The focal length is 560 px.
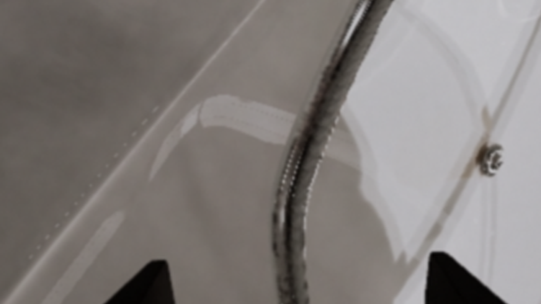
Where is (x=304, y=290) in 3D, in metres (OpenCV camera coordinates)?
(0.012, 0.046, 0.193)

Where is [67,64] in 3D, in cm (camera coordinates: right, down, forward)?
(-4.1, -1.8, 11.7)

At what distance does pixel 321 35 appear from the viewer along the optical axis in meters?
0.270

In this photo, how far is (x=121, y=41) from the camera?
0.392ft

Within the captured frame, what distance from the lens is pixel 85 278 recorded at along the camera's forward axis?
19.8cm

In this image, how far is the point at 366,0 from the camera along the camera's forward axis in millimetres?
179

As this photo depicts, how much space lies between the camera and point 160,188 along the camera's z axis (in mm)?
238

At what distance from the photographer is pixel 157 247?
227mm

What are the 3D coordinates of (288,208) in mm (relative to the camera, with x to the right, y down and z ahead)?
(6, 18, 186)

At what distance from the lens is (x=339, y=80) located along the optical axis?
0.181m

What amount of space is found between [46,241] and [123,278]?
0.074m

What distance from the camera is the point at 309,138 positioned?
0.182 m

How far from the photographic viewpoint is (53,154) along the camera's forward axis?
0.419 feet

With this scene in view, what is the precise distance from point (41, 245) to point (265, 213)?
14.9 cm
